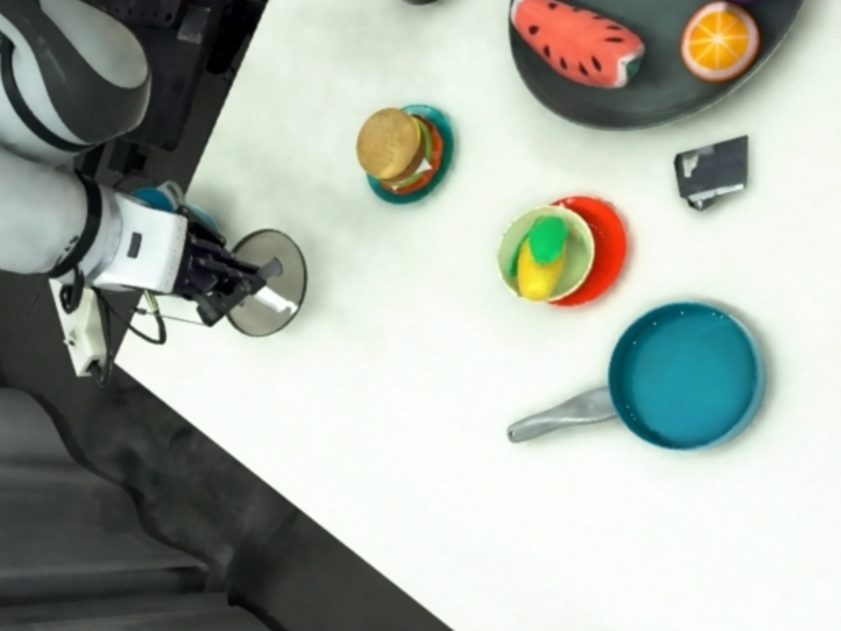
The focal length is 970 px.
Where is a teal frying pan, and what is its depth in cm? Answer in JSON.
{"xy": [699, 353], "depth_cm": 74.9}
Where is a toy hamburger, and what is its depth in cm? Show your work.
Position in the image: (391, 139)
Edge pixels: (363, 122), (432, 174)
Size in the image = sqrt((432 - 363)^2 + (174 - 122)^2) = 86 px
Real size ≈ 8.1 cm
Depth = focal length * real size / size in the image = 970 * 8.1 / 86 = 91.4 cm
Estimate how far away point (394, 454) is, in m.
0.911
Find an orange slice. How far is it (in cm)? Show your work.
Position in the image: (720, 27)
Edge pixels: (693, 16), (745, 68)
Size in the image = sqrt((745 - 693)^2 + (68 - 16)^2) = 74 px
Real size ≈ 5.7 cm
Depth = focal length * real size / size in the image = 970 * 5.7 / 74 = 74.7 cm
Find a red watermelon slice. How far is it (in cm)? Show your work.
Position in the image: (586, 36)
Edge pixels: (560, 73), (585, 11)
Size in the image = sqrt((585 - 560)^2 + (73 - 11)^2) = 67 px
Real size ≈ 5.4 cm
Depth = focal length * real size / size in the image = 970 * 5.4 / 67 = 78.2 cm
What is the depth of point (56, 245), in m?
0.745
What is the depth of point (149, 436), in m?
2.250
